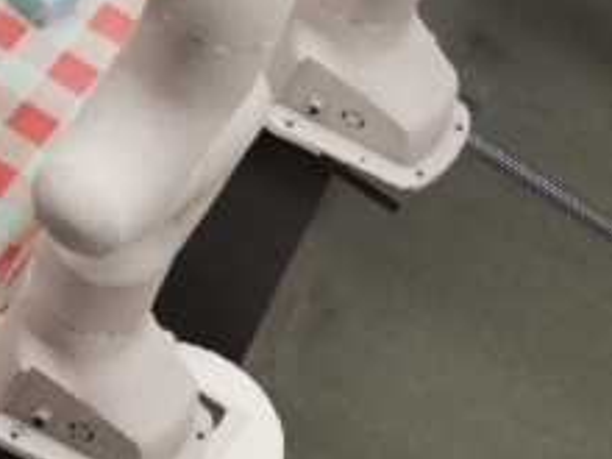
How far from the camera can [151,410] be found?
4245mm

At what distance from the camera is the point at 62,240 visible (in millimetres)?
4018

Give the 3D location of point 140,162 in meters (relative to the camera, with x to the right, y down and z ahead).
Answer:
(-0.136, -0.055, 3.984)

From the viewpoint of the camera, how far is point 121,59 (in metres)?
3.99

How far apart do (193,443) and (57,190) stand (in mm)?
412

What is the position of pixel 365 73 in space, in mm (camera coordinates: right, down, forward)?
(56, -146, 4558)

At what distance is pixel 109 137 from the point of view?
3985mm

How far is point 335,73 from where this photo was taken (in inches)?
179.51

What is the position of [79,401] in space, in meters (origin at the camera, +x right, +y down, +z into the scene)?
(-0.197, 0.150, 4.231)

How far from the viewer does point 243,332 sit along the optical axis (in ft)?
15.82

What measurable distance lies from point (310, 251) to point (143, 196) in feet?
2.73

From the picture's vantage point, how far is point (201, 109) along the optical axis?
396.4 cm

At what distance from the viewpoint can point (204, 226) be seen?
4761mm

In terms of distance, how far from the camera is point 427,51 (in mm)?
4597
